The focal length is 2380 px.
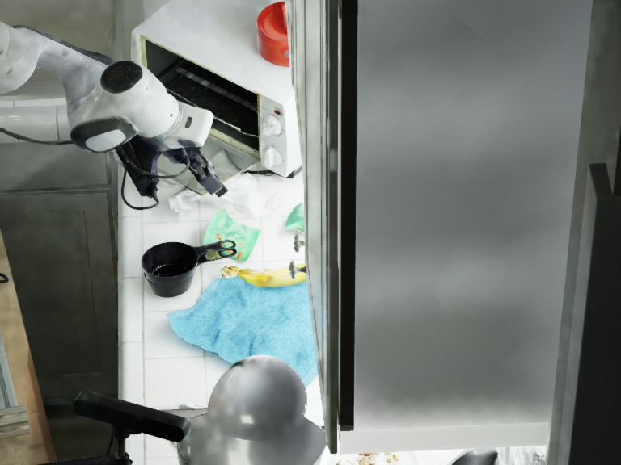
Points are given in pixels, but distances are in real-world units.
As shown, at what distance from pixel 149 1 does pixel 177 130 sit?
0.801 meters

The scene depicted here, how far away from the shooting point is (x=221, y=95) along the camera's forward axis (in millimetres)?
4514

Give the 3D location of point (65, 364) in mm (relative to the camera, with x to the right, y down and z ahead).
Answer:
(-519, 280, 5035)

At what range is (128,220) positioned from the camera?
4324mm

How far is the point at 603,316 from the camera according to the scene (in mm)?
2799

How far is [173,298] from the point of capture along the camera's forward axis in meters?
4.187

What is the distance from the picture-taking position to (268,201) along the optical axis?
4.347m

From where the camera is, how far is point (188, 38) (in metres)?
4.387

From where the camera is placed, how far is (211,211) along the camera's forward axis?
4.344m

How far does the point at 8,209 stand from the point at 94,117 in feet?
2.537

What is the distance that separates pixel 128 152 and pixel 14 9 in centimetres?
96.3

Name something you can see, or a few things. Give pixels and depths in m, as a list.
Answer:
- yellow banana [269, 280]: 4.152 m
- black measuring cup [160, 267]: 4.212 m
- door [327, 182]: 2.958 m

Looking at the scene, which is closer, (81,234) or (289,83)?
(289,83)

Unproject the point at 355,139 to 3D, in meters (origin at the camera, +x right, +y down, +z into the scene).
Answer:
(0.055, -0.114, 2.898)

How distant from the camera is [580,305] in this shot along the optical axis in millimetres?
2823

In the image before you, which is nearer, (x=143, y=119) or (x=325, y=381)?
(x=325, y=381)

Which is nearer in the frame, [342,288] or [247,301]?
[342,288]

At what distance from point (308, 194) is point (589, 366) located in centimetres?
62.6
